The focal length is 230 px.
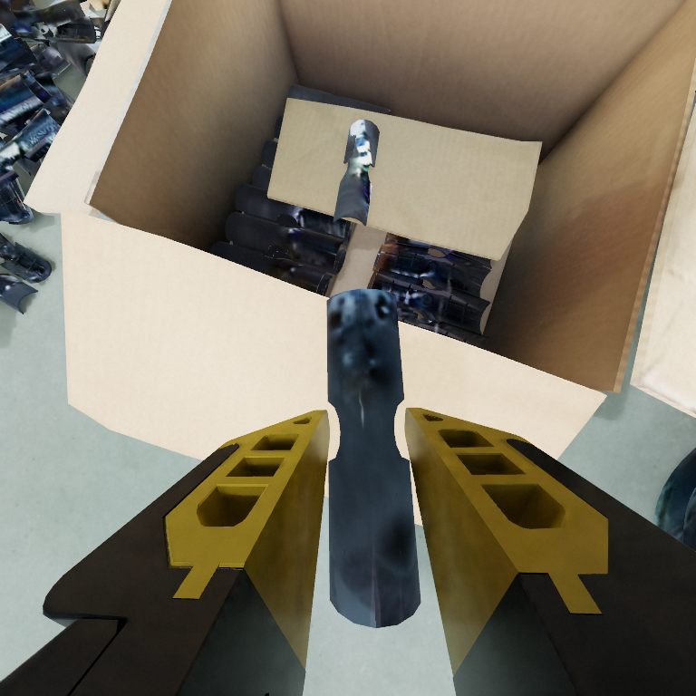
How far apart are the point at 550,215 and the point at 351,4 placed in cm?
25.7

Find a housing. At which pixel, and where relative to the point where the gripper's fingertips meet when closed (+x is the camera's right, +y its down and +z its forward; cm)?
(386, 536), offset (0.6, 3.6, -1.5)

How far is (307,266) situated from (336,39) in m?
0.221

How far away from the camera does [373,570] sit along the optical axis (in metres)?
0.077

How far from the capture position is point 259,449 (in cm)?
6.7

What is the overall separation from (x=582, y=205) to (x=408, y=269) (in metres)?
0.142

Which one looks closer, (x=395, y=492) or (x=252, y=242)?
(x=395, y=492)

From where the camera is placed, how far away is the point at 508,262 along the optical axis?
0.851ft

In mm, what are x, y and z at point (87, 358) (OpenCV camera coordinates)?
(-172, 7, 152)

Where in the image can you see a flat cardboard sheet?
[456, 190]

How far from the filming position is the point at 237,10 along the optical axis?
18.6 centimetres

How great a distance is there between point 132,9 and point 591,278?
1.380 ft

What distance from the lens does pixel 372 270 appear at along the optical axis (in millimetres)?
257

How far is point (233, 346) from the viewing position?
0.466ft

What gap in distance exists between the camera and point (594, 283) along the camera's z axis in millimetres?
151

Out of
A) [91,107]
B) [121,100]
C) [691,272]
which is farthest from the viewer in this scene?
[91,107]

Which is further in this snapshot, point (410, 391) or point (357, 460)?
point (410, 391)

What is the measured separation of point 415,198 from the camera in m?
0.235

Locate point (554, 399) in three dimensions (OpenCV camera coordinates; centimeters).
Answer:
(11.2, 2.8, 12.5)
